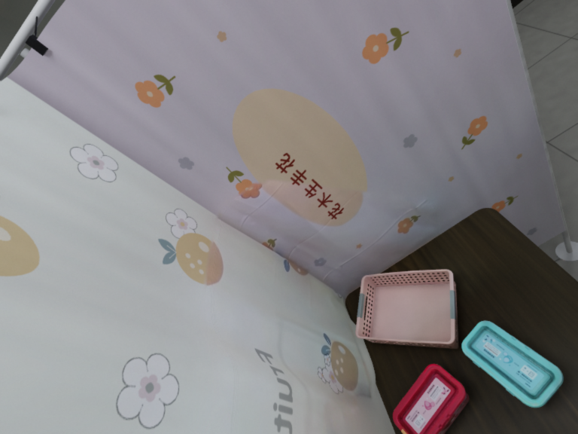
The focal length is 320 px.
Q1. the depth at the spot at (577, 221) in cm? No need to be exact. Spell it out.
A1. one hundred forty-nine centimetres

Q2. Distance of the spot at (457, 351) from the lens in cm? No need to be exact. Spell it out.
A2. eighty-seven centimetres

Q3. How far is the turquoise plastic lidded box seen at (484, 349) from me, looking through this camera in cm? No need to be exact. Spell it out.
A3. seventy-six centimetres

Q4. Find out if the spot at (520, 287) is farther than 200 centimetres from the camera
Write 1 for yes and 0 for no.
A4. 0

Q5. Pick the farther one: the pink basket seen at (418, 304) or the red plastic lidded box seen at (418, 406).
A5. the pink basket

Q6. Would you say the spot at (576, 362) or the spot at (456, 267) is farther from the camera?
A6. the spot at (456, 267)

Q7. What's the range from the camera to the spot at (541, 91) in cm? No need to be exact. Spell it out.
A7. one hundred ninety-six centimetres

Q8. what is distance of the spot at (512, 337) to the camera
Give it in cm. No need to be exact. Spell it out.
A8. seventy-three centimetres

